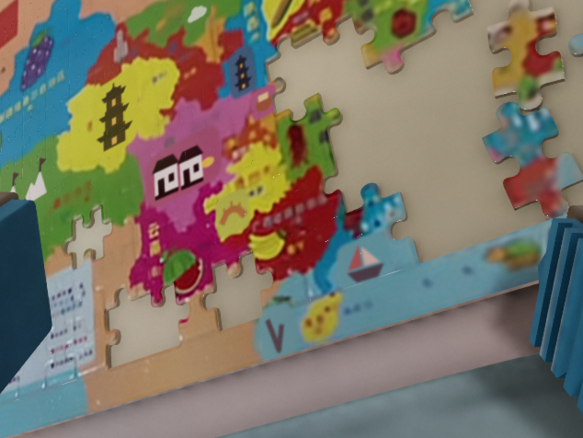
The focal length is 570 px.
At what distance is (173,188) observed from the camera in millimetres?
255

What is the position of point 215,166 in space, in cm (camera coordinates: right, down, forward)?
(-3.3, -2.3, 24.5)

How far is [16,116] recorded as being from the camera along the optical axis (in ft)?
1.13

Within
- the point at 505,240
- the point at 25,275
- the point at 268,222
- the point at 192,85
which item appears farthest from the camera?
the point at 192,85

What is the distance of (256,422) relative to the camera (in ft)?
0.68

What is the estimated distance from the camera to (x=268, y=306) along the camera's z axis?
21.1 centimetres

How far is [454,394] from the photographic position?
5.47 inches

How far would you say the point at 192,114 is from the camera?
10.30 inches

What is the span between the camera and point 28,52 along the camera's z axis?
0.36 metres

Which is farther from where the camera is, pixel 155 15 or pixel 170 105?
pixel 155 15

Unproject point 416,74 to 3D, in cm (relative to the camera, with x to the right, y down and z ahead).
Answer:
(4.5, -5.2, 20.7)

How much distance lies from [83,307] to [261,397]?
0.11m

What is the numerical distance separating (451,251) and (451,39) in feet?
0.25

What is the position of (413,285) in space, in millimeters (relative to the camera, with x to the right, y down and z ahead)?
(39, 22, 184)

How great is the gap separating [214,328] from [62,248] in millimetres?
110

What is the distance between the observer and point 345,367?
0.20m

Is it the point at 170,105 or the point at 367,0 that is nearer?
the point at 367,0

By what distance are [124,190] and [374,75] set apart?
0.13 meters

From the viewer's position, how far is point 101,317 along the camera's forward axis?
0.846ft

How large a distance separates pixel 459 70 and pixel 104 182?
0.579 ft

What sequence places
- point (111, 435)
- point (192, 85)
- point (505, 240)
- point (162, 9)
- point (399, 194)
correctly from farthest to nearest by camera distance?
point (162, 9) → point (192, 85) → point (111, 435) → point (399, 194) → point (505, 240)

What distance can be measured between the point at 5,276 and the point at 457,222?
0.14m
